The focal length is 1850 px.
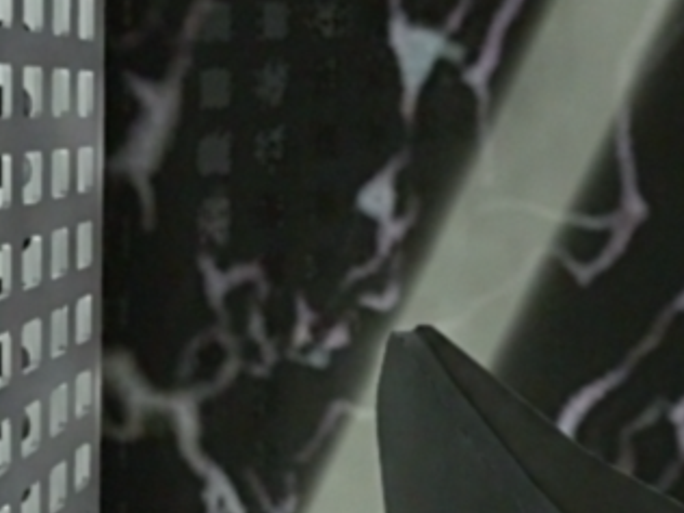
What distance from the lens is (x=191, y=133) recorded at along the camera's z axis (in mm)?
266

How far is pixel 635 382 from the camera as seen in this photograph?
9.70 inches

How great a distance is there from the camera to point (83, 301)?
0.264m

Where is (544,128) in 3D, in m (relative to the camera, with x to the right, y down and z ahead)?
(0.026, -0.017, 0.247)

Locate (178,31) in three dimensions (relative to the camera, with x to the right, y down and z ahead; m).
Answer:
(-0.023, -0.032, 0.265)

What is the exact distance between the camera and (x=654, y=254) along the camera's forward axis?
24.4cm

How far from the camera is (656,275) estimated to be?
24.4 cm

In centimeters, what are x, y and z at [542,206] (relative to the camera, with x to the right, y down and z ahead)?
(2.6, -0.7, 24.9)

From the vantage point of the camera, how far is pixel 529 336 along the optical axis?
0.823 feet

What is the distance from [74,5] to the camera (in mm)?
239

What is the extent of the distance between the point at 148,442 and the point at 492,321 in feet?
0.185

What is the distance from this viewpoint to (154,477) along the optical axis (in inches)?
10.77

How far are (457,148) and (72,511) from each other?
0.071 meters

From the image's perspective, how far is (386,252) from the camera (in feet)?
0.843
